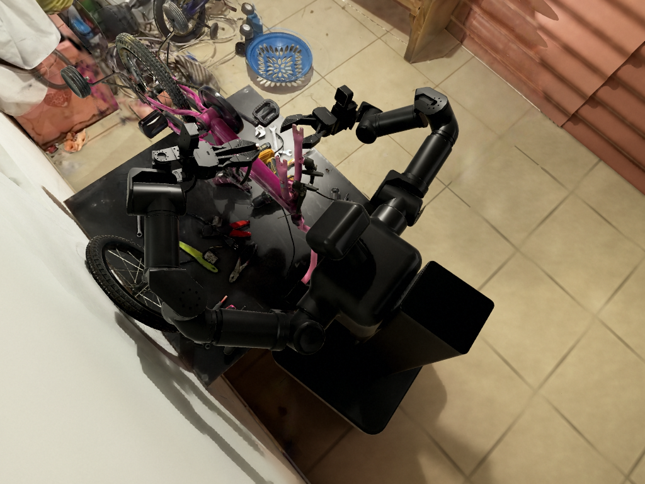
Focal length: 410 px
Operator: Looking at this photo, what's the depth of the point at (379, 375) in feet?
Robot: about 5.6 feet
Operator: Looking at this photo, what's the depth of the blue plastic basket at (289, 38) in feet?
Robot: about 9.1 feet
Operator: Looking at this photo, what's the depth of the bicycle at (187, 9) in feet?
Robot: about 8.6 feet
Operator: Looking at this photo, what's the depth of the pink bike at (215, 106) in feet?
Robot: about 4.2 feet
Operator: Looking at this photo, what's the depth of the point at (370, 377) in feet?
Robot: about 6.0 feet
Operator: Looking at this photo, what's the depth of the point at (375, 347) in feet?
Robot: about 4.5 feet
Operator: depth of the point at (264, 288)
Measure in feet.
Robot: about 4.8 feet
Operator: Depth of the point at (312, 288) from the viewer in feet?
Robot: about 3.4 feet
